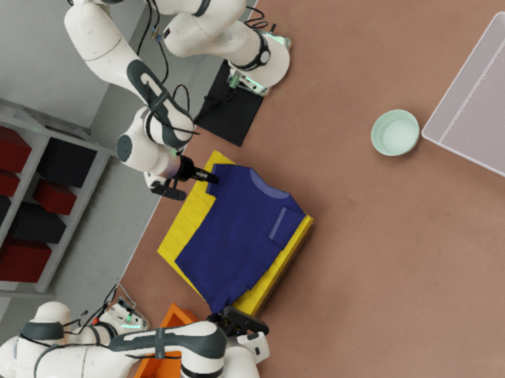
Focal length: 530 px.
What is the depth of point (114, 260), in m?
3.09
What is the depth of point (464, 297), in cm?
122.4
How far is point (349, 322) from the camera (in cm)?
138.7
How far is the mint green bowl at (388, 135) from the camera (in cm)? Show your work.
Real span ≈ 11.8 cm
Opposite edges: (371, 140), (417, 125)
Apparent span = √((417 − 371)² + (140 − 125)²) = 48 px
Depth = focal length × real span ÷ apparent span = 530 × 11.8 ÷ 48 = 130.3 cm
